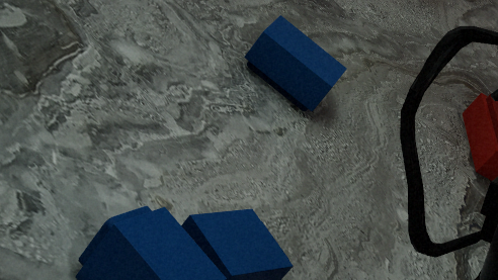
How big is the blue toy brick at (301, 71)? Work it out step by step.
True size ≈ 4.8 cm
Opposite edges: (259, 37), (327, 92)
Size in the image = sqrt((327 - 259)^2 + (92 - 37)^2) = 87 px
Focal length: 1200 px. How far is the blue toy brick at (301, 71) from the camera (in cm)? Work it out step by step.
Depth = focal length * true size / size in the image = 1200 * 4.8 / 87 = 66.2 cm
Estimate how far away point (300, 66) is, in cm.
64.9
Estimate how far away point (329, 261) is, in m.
0.577
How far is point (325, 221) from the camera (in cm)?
60.0
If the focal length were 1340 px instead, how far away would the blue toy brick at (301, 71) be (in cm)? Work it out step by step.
Depth = focal length * true size / size in the image = 1340 * 4.8 / 87 = 73.9 cm
